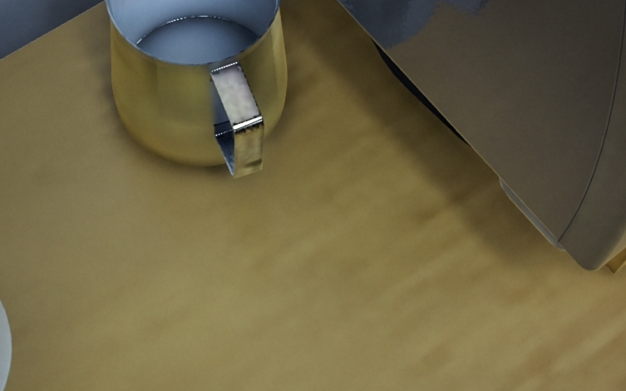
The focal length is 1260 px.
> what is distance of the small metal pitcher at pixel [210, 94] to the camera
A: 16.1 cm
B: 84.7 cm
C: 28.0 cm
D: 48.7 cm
D: 48.7 cm
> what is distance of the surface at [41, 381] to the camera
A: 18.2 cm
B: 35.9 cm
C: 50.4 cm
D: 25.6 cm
C: 50.4 cm
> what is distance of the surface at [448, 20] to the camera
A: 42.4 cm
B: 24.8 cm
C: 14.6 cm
A: 42.4 cm
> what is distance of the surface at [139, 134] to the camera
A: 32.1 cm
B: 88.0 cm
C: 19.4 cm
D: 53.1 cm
D: 53.1 cm
